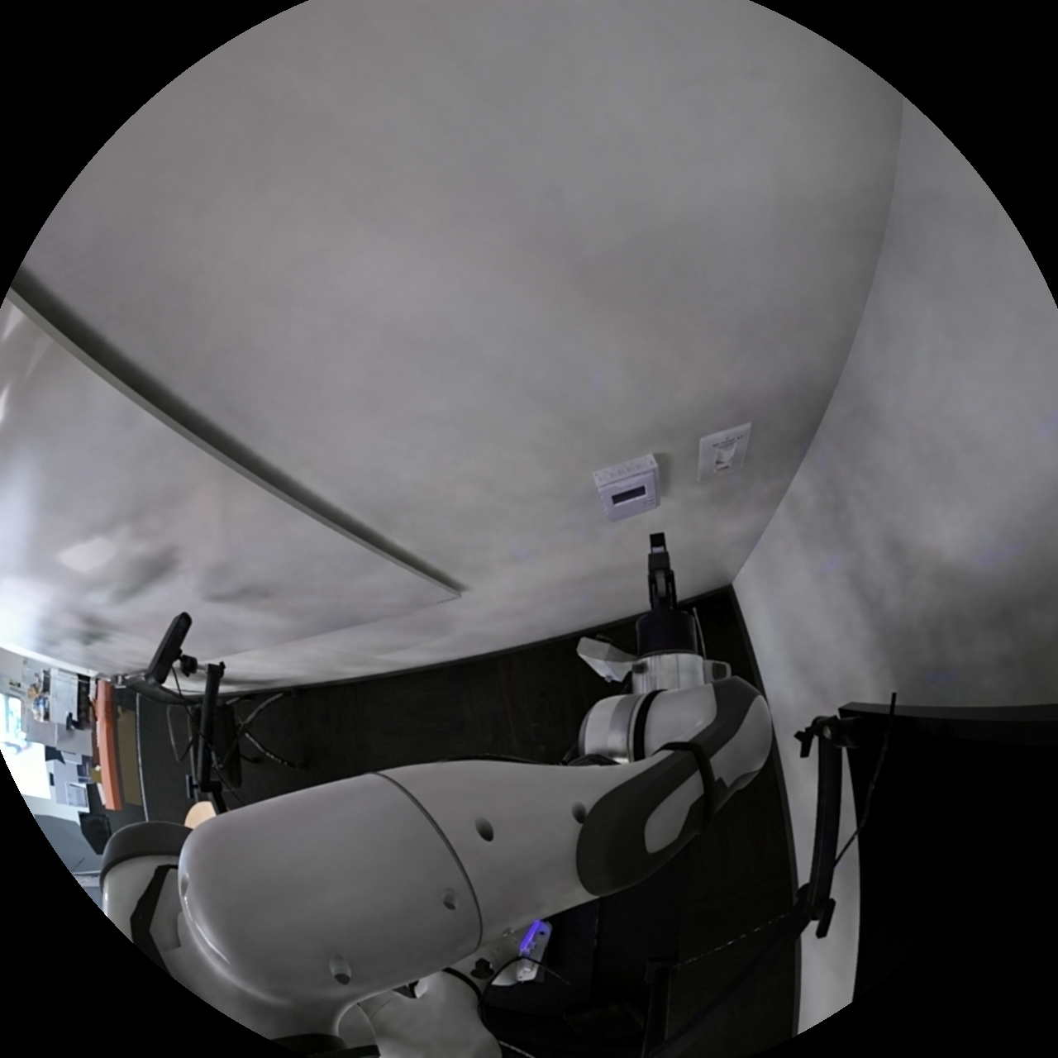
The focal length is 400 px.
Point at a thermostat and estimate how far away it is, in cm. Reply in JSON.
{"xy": [628, 493], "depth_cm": 52.4}
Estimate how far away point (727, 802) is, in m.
1.088
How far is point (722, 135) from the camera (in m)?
0.146
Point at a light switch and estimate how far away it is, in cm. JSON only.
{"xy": [731, 438], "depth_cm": 47.2}
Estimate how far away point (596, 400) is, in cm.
38.3
